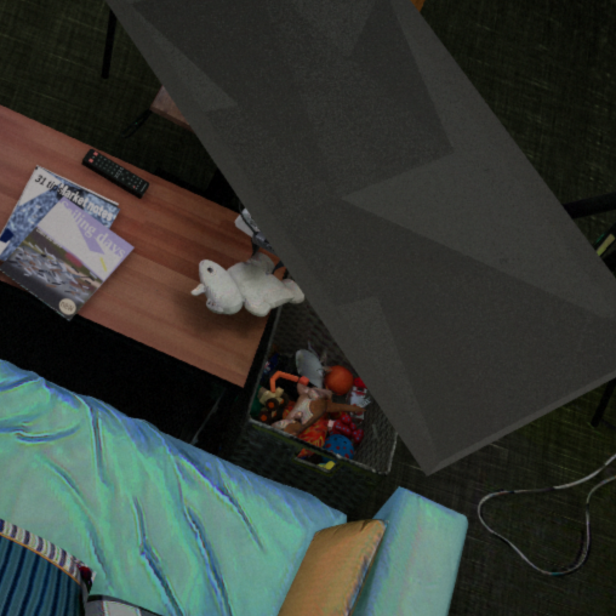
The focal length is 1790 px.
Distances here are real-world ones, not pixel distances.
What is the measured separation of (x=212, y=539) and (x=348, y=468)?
456mm

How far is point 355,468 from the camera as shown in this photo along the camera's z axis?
13.542 feet

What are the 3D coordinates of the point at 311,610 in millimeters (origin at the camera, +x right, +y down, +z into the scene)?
(6, 614, 3627)

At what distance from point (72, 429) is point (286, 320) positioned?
0.872 m

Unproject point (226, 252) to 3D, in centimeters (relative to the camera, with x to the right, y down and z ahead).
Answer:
(-19.1, -12.9, 417.1)

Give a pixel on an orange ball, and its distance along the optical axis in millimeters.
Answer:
(337, 382), 4569 millimeters

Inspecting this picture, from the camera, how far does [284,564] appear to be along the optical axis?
3.839 metres

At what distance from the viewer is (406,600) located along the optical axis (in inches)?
142.72

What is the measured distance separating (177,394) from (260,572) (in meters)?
0.739

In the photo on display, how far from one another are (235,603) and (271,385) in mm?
803

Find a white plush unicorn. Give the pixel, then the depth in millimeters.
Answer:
(221, 286), 3948 millimeters

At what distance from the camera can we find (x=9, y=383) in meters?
3.833

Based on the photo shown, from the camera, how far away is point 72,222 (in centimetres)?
404.5

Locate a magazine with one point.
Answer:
[85,254]

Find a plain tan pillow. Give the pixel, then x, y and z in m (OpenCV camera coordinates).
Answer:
(338, 564), at (0.064, 0.528, 3.675)

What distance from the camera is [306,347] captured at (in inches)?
181.12

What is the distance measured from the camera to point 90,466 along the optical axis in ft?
12.467

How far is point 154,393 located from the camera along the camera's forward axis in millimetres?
4400

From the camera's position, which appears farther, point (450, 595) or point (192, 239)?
point (192, 239)

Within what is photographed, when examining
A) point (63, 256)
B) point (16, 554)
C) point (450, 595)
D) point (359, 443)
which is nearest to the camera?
point (16, 554)

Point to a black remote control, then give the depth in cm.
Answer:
(130, 178), 416.2 cm
